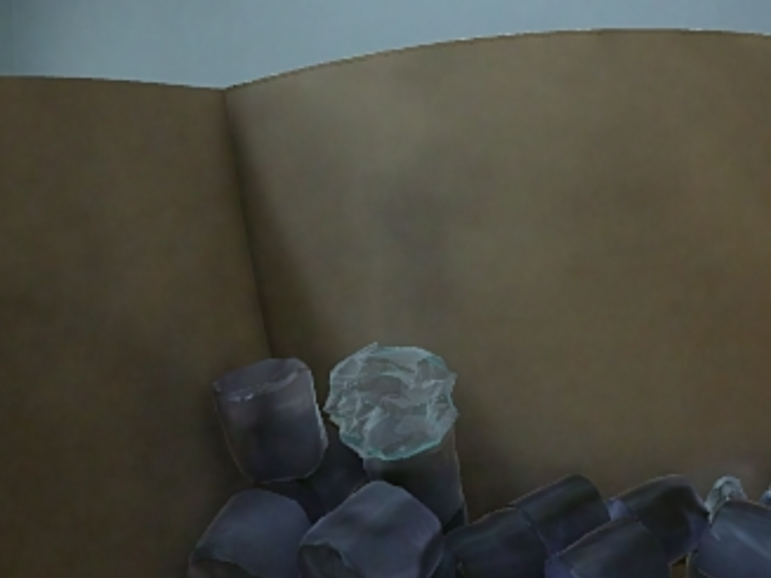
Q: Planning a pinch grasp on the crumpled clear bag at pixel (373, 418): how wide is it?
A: 2.8 inches wide.
